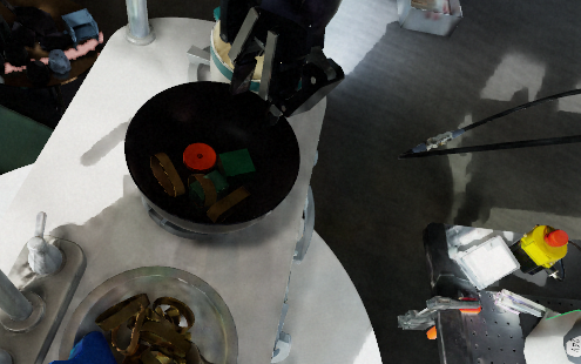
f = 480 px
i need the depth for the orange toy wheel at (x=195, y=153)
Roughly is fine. 52 centimetres
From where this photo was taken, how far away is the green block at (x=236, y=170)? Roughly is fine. 50 centimetres
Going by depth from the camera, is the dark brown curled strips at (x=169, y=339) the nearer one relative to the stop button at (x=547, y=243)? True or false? true
